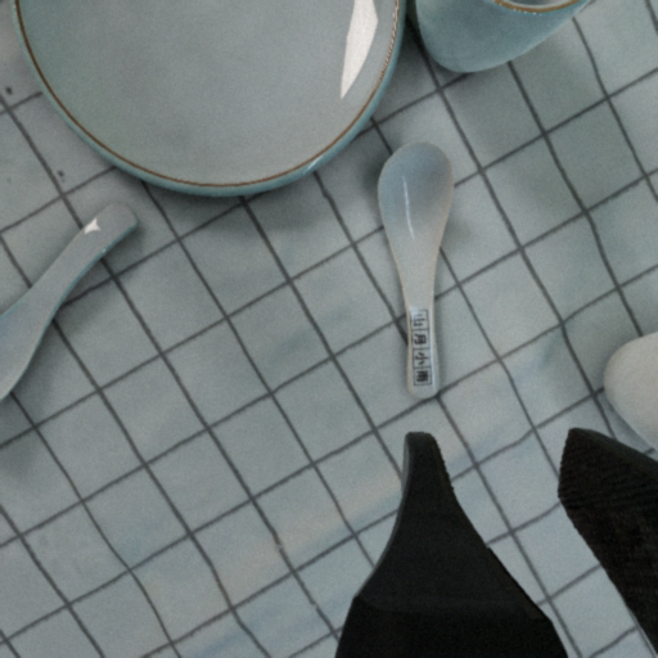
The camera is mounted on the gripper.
Query: How much lateral travel brings the tool tip in line with the plain spoon seen at (43, 307) (cm)?
Result: 18.9 centimeters left
Query: How far ahead of your fingertips is the spoon seen at (418, 215), counting only the way the gripper faces (cm)?
Result: 13.2 centimeters
Query: How far must I translate sideways so my jaws align with the surface at (564, 86) (cm)?
Result: 7.7 centimeters right
Query: How far should you strafe to line up with the surface at (62, 492) (cm)?
Result: 19.1 centimeters left
Query: In tool terms, how much left/right and up/down until the tool tip points at the spoon seen at (418, 215) (cm)?
Result: 0.0 centimeters left, 5.6 centimeters up
Query: How far must I translate sideways so my jaws align with the surface at (126, 328) (cm)?
Result: 15.4 centimeters left
Query: vertical gripper-frame offset to the surface at (564, 86) (cm)?
Result: 12.0 centimeters up
